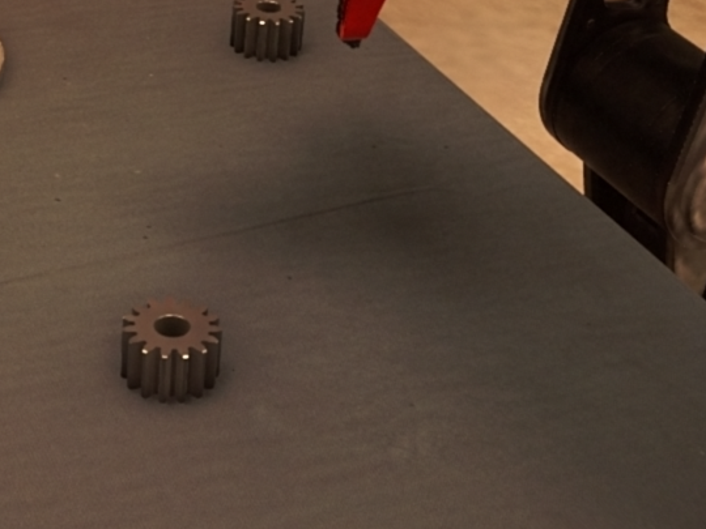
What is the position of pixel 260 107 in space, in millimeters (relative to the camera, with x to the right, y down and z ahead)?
(-51, -86, 870)

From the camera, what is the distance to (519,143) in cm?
87.0

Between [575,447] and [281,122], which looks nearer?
[575,447]

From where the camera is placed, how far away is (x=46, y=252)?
736 millimetres

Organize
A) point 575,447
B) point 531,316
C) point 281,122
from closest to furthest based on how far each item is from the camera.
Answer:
point 575,447, point 531,316, point 281,122

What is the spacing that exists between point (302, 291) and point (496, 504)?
15.5cm

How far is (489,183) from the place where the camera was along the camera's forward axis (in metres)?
0.831

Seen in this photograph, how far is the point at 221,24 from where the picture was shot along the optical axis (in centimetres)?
94.8

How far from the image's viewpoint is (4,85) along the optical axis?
33.85 inches

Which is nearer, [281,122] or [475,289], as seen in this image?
[475,289]

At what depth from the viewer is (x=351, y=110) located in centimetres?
87.9

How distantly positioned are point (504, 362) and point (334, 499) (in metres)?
0.124

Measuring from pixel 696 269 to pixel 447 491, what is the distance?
27.55 inches

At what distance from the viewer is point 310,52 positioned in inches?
36.62

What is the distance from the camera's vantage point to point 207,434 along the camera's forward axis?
2.113 ft

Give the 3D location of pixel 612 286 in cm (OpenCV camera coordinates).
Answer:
(12.4, 1.1, 76.5)

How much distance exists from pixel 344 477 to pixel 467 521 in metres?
0.052
